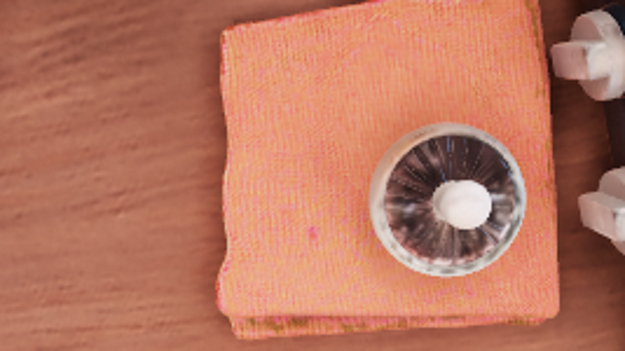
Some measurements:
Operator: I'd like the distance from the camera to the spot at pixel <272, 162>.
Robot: approx. 28.3 cm
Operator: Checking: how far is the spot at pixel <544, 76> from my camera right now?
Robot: approx. 29.2 cm
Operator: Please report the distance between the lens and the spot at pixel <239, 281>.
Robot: approx. 28.2 cm
